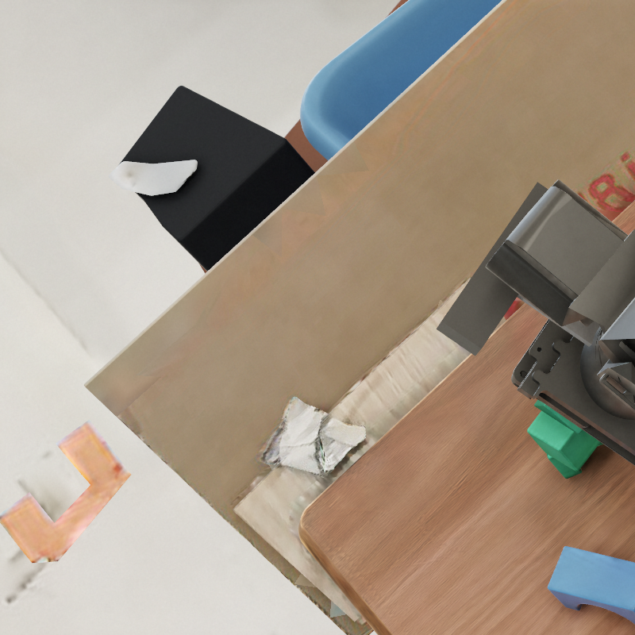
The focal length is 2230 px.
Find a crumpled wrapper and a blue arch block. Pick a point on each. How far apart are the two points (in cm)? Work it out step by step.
Crumpled wrapper: pixel (313, 452), depth ~ 145.2 cm
Blue arch block: pixel (577, 566), depth ~ 131.1 cm
Offset in the image plane ~ 17.7 cm
Depth offset = 145.2 - 131.1 = 14.1 cm
Total distance = sqrt(offset in the image plane**2 + depth offset**2) = sqrt(17.7**2 + 14.1**2) = 22.6 cm
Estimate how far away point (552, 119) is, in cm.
143.7
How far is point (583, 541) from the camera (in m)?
1.354
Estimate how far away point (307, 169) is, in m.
1.659
